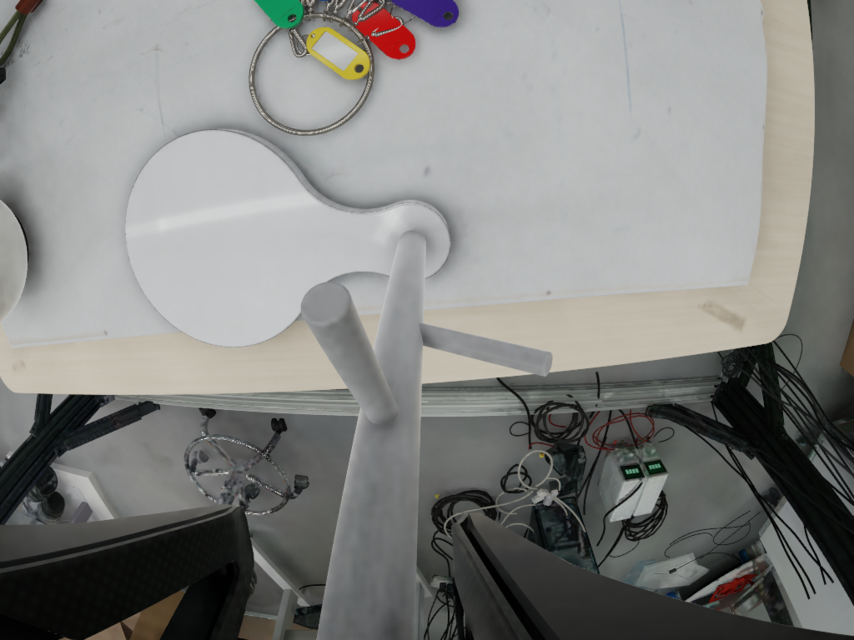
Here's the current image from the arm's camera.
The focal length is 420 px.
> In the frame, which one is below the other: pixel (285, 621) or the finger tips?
pixel (285, 621)
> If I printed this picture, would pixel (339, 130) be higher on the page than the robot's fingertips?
yes
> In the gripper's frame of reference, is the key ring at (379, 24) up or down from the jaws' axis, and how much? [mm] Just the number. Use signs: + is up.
213
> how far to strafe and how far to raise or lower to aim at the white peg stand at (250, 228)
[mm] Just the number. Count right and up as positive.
-107, 86
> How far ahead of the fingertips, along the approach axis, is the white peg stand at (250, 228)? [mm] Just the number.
207
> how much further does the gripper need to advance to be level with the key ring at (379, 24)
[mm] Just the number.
171
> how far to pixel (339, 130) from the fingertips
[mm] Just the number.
252
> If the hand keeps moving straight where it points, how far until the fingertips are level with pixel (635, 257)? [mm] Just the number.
227
